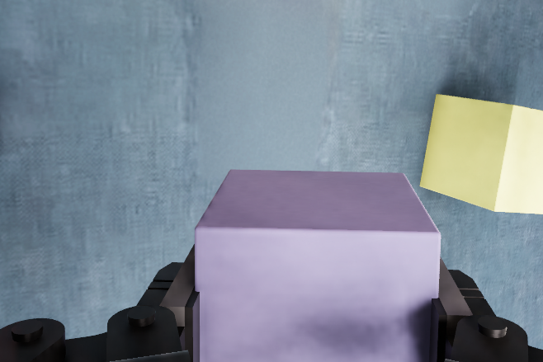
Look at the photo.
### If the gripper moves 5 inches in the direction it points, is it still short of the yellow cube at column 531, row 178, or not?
yes

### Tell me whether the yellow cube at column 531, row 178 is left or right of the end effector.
right

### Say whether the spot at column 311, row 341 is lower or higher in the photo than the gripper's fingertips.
lower

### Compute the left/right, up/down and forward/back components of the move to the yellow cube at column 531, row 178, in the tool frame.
right: 5.7 inches, down: 1.4 inches and forward: 9.9 inches

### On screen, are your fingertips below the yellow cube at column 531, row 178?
yes

